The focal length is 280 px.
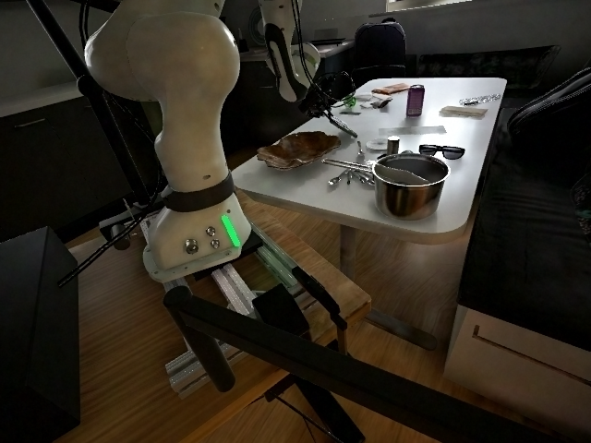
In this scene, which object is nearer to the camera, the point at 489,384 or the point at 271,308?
the point at 271,308

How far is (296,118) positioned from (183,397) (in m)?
2.541

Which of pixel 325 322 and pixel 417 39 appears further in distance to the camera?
pixel 417 39

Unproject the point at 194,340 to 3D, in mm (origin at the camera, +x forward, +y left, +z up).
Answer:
(309, 110, -129)

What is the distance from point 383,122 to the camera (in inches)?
48.98

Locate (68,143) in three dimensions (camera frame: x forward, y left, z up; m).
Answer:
(2.027, 1.617, 0.557)

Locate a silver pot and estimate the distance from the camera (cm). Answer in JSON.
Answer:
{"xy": [406, 207], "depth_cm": 64.8}

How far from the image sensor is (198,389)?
40.6 cm

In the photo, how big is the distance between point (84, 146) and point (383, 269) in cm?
227.2

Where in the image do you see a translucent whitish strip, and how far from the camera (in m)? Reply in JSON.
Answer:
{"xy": [439, 130], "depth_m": 1.090}

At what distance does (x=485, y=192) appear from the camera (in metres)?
1.091

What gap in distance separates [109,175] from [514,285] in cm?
264.7

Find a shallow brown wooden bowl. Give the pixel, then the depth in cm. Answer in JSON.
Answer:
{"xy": [303, 148], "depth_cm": 107.2}

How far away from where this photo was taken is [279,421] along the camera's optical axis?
3.298 ft

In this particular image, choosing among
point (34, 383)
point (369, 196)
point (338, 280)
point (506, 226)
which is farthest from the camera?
point (506, 226)

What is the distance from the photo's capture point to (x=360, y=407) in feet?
3.298

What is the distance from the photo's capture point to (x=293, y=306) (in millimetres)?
419

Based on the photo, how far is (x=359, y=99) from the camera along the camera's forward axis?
1559 mm

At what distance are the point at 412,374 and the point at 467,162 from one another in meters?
0.787

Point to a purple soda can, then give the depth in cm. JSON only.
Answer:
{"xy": [412, 112], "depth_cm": 122.6}

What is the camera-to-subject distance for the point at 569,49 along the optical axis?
6.099 ft
